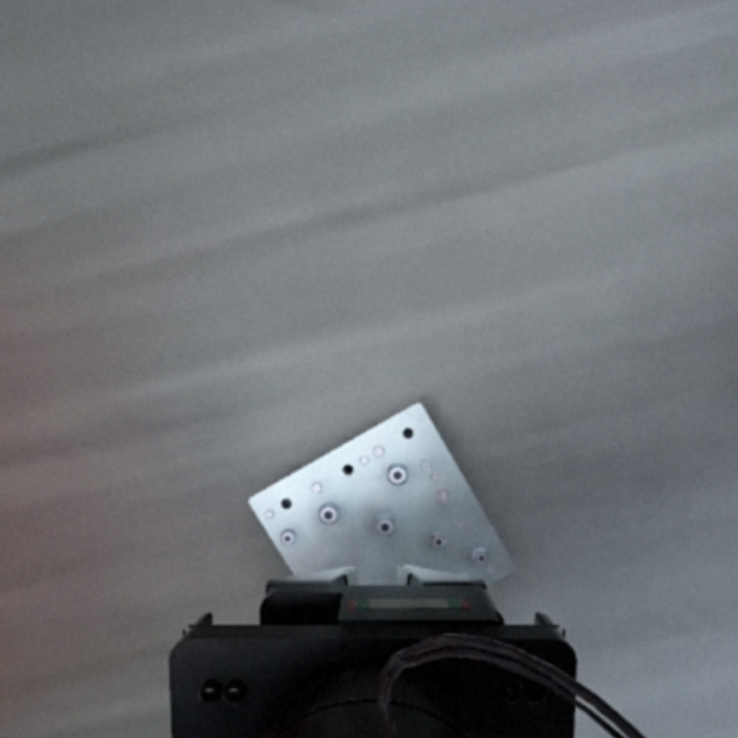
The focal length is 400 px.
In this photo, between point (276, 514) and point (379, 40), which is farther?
point (379, 40)

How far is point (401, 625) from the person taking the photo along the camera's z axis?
9.4 cm

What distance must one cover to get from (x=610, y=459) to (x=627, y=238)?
140 mm

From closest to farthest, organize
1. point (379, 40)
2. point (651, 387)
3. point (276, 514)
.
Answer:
point (276, 514) → point (651, 387) → point (379, 40)

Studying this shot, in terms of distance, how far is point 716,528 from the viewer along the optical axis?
238 mm

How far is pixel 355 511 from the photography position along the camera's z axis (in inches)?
8.48

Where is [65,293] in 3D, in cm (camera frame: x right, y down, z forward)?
(-19.4, -4.2, 27.6)

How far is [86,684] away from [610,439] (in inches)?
15.71

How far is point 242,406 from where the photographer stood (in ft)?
0.864

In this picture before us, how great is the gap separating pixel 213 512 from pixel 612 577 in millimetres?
273

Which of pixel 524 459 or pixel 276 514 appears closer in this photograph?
pixel 276 514

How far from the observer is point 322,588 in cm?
11.3

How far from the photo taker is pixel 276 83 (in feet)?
0.909

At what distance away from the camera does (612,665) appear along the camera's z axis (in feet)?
0.769

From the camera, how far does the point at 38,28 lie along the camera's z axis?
28.8 cm

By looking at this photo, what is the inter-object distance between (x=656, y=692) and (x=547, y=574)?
11.6 cm

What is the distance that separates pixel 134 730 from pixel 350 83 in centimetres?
45.6

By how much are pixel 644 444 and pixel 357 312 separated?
20.7cm

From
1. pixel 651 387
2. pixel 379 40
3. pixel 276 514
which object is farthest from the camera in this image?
pixel 379 40

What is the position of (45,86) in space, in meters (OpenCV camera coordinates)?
(-0.198, -0.166, 0.286)

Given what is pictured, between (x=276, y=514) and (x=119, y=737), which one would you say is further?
(x=119, y=737)

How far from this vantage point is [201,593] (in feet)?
0.838

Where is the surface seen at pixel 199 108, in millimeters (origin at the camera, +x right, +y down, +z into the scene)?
(-103, -153, 279)
